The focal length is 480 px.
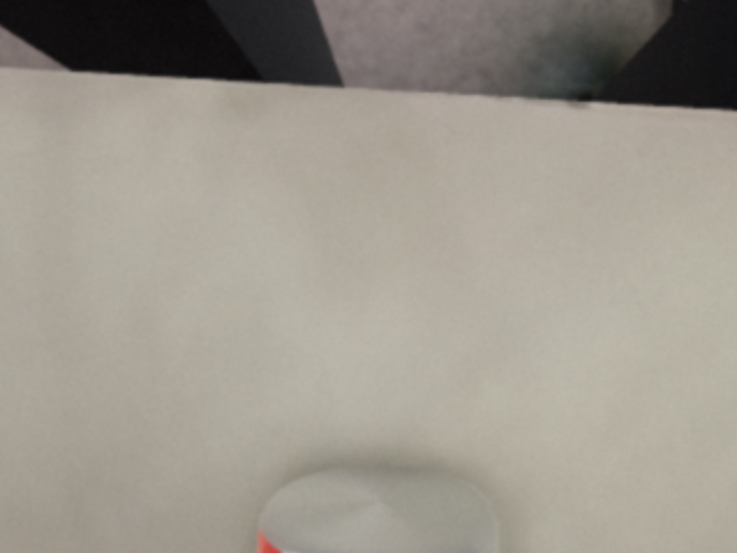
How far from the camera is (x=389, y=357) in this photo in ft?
0.424

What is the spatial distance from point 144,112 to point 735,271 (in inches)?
6.55

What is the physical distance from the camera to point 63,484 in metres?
0.138

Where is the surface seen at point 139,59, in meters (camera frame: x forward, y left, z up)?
(0.343, 0.148, 0.147)

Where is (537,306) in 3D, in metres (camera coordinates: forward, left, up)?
(0.125, -0.047, -0.008)

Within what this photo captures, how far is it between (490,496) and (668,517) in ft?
0.156

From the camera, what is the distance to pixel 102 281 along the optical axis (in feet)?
0.454

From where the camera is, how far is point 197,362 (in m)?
0.135

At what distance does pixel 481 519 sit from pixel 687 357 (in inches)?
2.87

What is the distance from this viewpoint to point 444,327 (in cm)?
12.8

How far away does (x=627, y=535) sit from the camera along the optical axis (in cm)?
12.1

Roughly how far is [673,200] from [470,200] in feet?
0.183

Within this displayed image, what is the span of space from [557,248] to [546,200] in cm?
1.4

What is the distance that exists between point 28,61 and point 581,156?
1161 mm

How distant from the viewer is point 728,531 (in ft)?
0.386

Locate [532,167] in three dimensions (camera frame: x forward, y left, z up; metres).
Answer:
(0.126, -0.047, 0.030)

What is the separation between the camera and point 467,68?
2.927ft

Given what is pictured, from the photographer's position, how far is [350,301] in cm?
13.1
